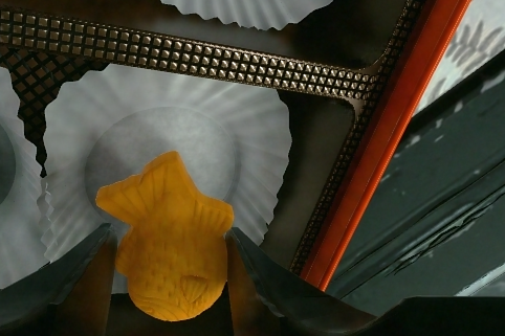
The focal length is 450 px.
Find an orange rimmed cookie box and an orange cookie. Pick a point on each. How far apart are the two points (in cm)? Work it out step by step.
Orange rimmed cookie box: pixel (368, 174), depth ≈ 12.3 cm
Orange cookie: pixel (191, 238), depth ≈ 13.2 cm
Gap across the image ≈ 5.3 cm
Depth gap = 13.2 − 12.3 = 0.9 cm
Distance = √(gap across the image² + depth gap²) = √(5.3² + 0.9²) = 5.4 cm
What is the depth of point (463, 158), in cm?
20.8
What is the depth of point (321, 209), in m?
0.14
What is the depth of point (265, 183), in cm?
15.9
